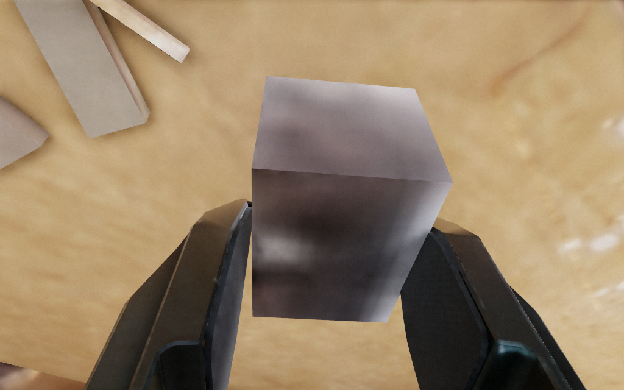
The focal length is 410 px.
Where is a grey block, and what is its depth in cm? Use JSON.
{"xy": [318, 231], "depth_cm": 8.2}
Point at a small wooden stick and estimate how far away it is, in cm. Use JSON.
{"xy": [110, 7], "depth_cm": 12.5}
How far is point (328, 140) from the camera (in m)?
0.078
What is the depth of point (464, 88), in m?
0.169
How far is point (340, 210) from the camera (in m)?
0.077
